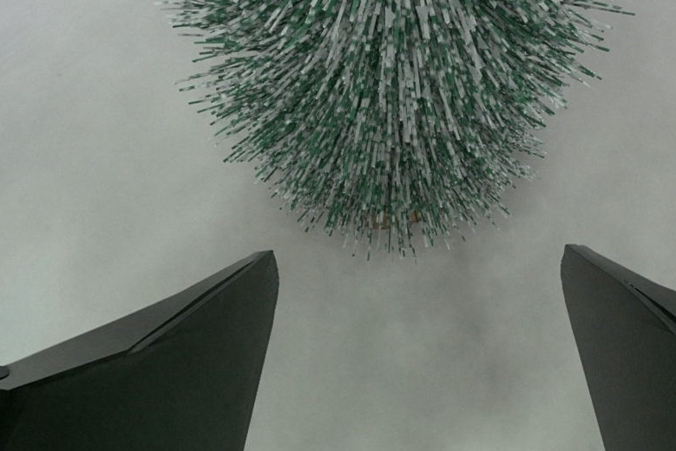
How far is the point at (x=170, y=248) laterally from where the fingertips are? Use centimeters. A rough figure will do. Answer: Left 11 centimeters
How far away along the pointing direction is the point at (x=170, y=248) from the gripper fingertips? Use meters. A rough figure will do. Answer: 0.05 meters
